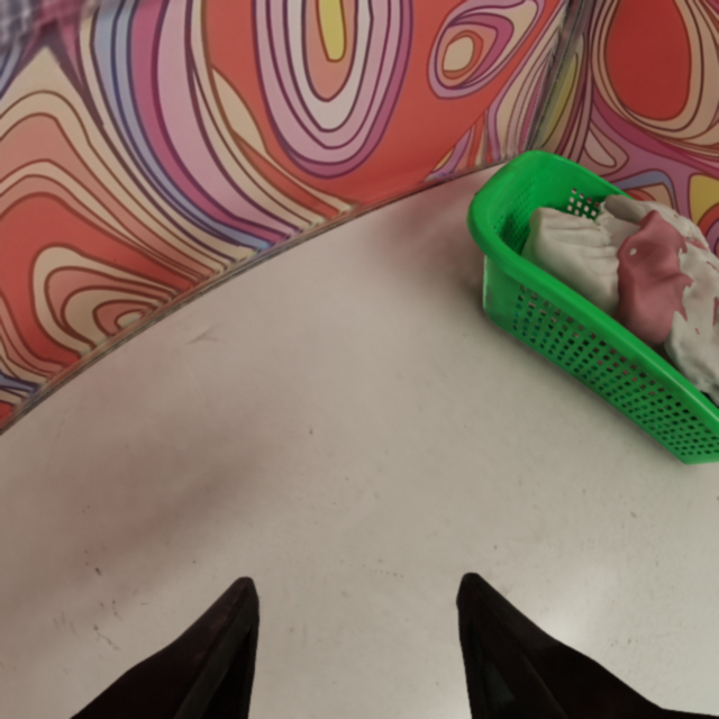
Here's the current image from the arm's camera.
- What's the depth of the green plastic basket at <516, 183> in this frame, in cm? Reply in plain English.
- Measured from the camera, the green plastic basket at <516, 183> is 30.2cm away.
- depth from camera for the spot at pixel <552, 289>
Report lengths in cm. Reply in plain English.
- The camera sees the spot at pixel <552, 289> at a depth of 21.3cm.
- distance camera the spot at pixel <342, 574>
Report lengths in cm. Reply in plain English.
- The scene depth at the spot at pixel <342, 574> is 20.8cm.
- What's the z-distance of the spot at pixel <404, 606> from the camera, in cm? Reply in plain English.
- The range from the camera to the spot at pixel <404, 606> is 19.9cm.
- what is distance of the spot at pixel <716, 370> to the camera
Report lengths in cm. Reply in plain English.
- The distance from the camera to the spot at pixel <716, 370> comes out to 18.3cm.
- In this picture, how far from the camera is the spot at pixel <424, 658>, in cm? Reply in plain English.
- From the viewpoint of this photo, the spot at pixel <424, 658> is 17.9cm away.
